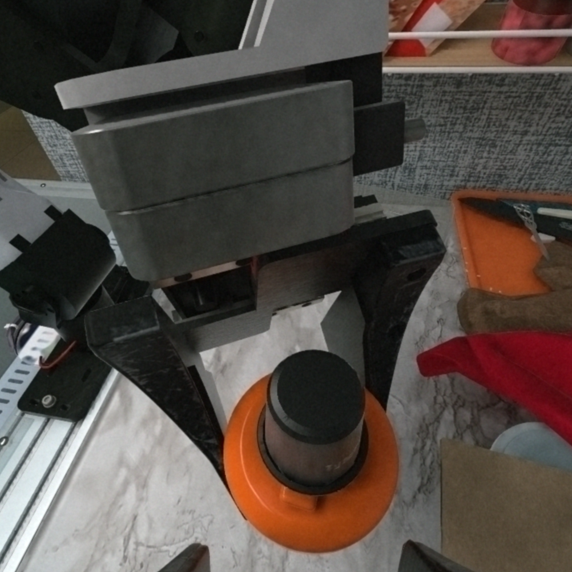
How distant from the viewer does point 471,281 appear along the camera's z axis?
16.50 inches

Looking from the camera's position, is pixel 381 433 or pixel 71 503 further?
pixel 71 503

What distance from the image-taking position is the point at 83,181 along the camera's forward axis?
64.3 cm

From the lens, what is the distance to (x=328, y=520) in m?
0.114

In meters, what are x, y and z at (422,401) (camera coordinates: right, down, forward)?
(0.130, 0.111, 0.343)

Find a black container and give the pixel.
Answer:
[314,428]

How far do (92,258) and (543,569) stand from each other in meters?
0.379

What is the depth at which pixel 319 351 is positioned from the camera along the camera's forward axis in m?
0.098

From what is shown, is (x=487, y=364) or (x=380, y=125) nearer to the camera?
(x=380, y=125)

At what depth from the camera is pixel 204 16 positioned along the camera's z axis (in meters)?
0.123

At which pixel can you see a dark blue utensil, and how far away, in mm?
[555,205], 508 mm

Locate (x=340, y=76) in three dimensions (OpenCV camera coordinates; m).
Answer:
(0.009, -0.037, 0.062)

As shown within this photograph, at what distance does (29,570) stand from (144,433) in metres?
0.120

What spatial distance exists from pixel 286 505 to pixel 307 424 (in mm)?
50

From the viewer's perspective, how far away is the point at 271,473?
10.8 cm

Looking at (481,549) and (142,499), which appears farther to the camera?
(142,499)

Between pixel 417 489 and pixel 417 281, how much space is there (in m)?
0.250

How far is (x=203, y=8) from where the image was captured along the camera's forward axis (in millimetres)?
122

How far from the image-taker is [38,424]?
0.335 m

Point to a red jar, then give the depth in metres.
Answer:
(538, 14), 0.297 metres
